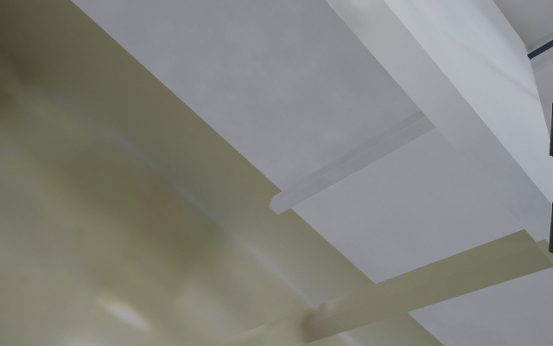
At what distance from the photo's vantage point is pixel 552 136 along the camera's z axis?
6.92 inches
